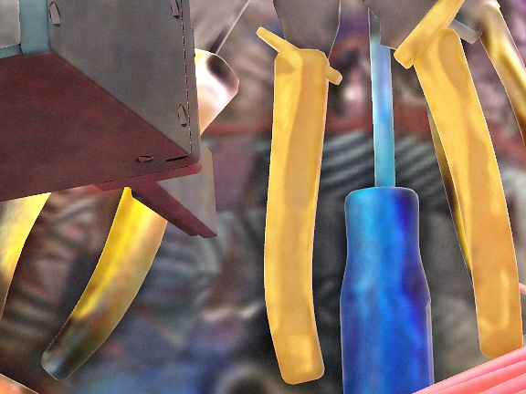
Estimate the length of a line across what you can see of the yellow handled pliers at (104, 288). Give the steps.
Actual size ≈ 1.4 cm
Edge pixels: (89, 281), (131, 302)
Size in the image = √((131 - 89)² + (302 - 281)²) = 47 px
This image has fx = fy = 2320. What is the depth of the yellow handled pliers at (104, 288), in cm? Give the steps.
Depth = focal length × actual size / size in the image = 2320 × 1.4 / 47 = 69.1 cm
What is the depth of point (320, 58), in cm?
71.5
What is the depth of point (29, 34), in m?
0.46
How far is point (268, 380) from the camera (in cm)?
71.8
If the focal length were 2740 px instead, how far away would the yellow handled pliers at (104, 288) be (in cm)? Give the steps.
Depth = focal length × actual size / size in the image = 2740 × 1.4 / 47 = 81.6 cm
